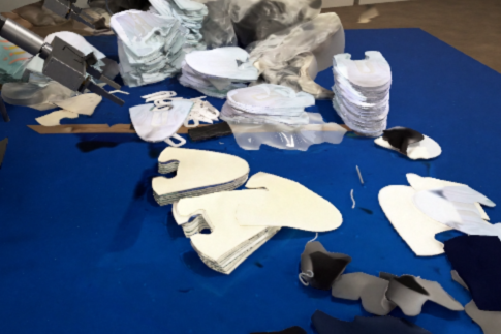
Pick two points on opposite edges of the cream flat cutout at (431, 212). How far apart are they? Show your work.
Real size ≈ 34.8 cm
Edge pixels: (387, 218), (495, 205)
Apparent size = sqrt((495 - 387)^2 + (218 - 205)^2) = 109 px
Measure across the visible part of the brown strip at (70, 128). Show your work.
Real size ≈ 41.3 cm
Edge pixels: (33, 129), (128, 128)
Apparent size = sqrt((128 - 33)^2 + (129 - 128)^2) = 95 px
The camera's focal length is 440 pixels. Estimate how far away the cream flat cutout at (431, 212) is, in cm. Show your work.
Distance = focal length * real size / apparent size = 440 * 34.8 / 109 = 140.5 cm
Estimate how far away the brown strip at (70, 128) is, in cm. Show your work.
Distance = focal length * real size / apparent size = 440 * 41.3 / 95 = 191.3 cm
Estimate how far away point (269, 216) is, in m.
1.316
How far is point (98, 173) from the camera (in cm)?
161.9
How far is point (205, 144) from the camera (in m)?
1.758
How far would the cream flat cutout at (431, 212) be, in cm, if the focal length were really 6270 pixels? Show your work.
Distance = focal length * real size / apparent size = 6270 * 34.8 / 109 = 2001.8 cm
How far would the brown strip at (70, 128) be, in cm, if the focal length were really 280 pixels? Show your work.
Distance = focal length * real size / apparent size = 280 * 41.3 / 95 = 121.7 cm
